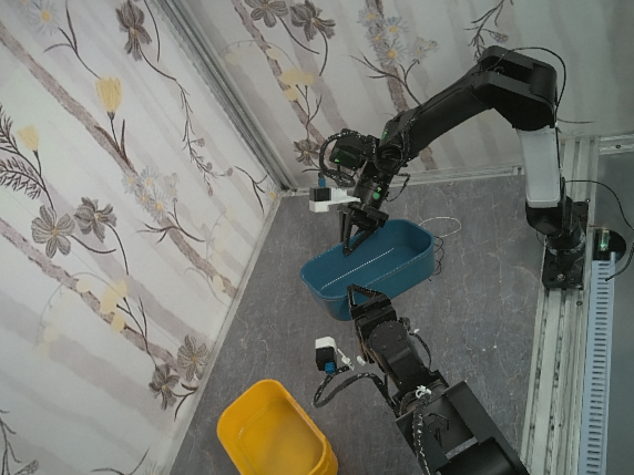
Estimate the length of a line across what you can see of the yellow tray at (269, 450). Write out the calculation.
Real size ≈ 16.4 cm
Opposite edges: (238, 469), (306, 414)
Size in the image = √((306 - 238)² + (469 - 414)²) = 87 px
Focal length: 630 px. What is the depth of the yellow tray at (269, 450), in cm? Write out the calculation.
Distance = focal length × real size / size in the image = 630 × 16.4 / 87 = 118.8 cm
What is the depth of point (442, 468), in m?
0.67
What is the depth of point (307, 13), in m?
1.37
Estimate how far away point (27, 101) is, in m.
1.16
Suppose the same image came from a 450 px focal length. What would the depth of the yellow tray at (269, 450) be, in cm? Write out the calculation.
Distance = focal length × real size / size in the image = 450 × 16.4 / 87 = 84.8 cm
